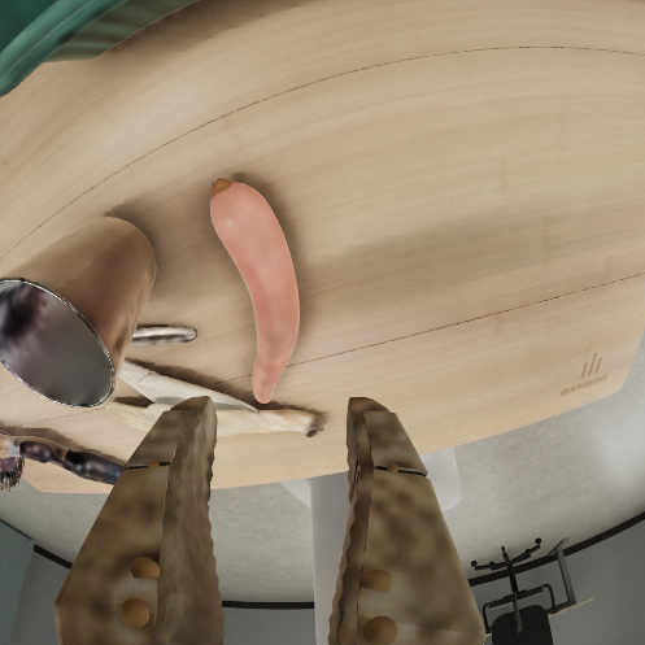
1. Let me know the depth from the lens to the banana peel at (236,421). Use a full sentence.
Measured from the camera, the banana peel at (236,421) is 22.9cm away.
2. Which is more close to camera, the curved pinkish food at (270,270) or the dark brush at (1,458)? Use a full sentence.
The curved pinkish food at (270,270) and the dark brush at (1,458) differ in depth, and the closer of them is the curved pinkish food.
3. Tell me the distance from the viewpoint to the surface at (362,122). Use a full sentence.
The photo places the surface at (362,122) at a depth of 13.8cm.
